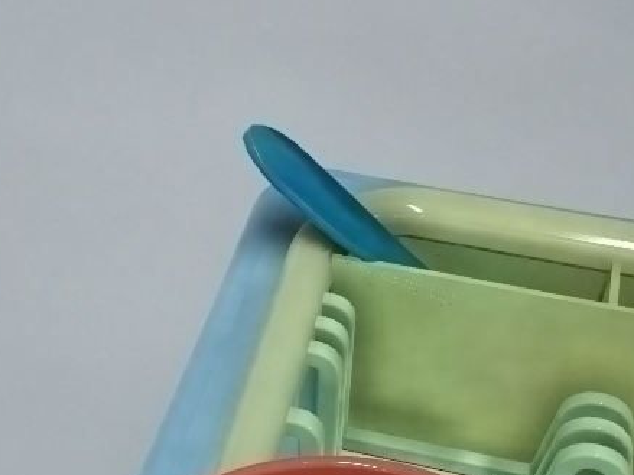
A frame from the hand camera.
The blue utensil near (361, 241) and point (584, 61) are 10.8 inches apart.
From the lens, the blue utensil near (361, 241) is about 12.3 inches away.
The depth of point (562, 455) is 11.8 inches.
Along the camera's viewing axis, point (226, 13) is 22.8 inches out.
